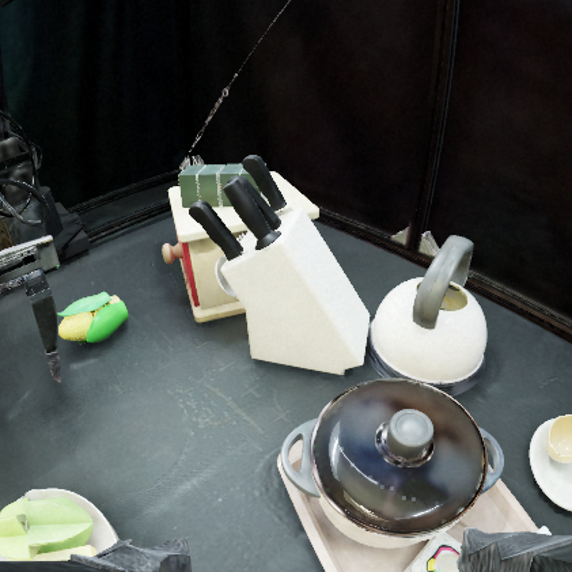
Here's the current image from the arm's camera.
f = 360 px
Distance of the white kettle at pixel <449, 343> relative to the cream toy pot at pixel <311, 489>? (Unit: millimetres) -> Approximately 177 millimeters
What distance is the white kettle at pixel <449, 343> from the camera at? (Unit: millimetres) -> Approximately 288 millimeters
Would you say the white knife block at pixel <317, 314> lies more than 120 millimeters from where the camera is? -> Yes
